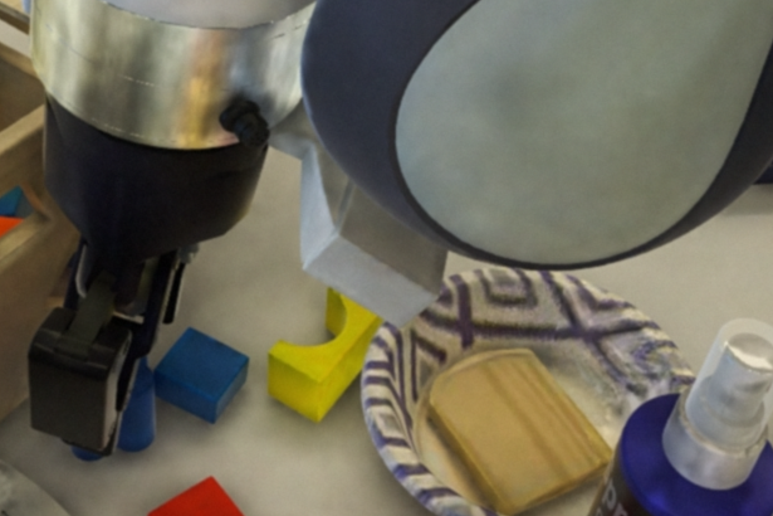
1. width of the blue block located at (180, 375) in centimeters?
3.8cm
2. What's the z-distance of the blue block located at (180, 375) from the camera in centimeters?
50.6cm
